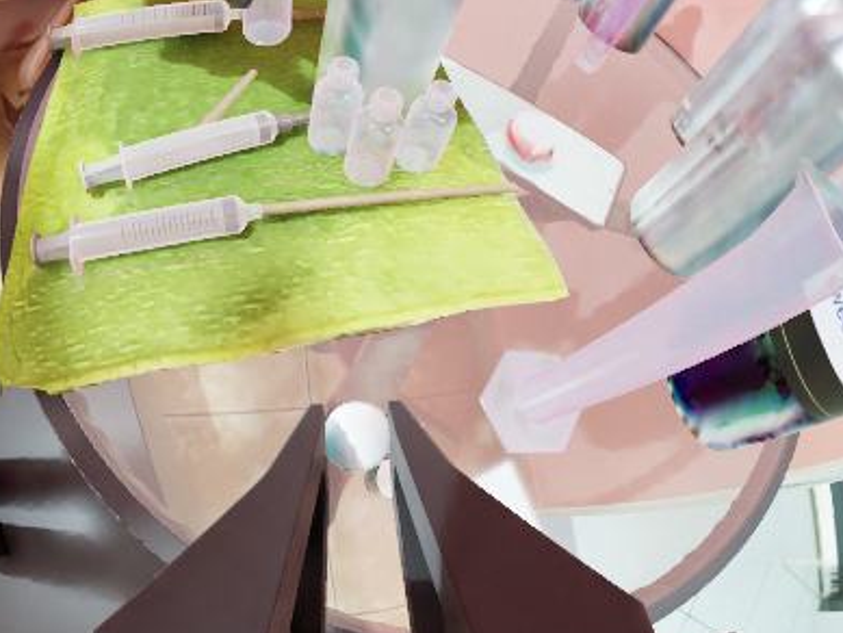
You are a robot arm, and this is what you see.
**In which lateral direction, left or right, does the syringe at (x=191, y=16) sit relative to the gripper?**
left

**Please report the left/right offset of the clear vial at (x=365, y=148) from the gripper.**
0.008 m right

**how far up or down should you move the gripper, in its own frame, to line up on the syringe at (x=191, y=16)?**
0.107 m up

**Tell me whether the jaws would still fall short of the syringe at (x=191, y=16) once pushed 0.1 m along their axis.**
yep

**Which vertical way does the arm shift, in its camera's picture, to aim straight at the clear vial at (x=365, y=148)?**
up

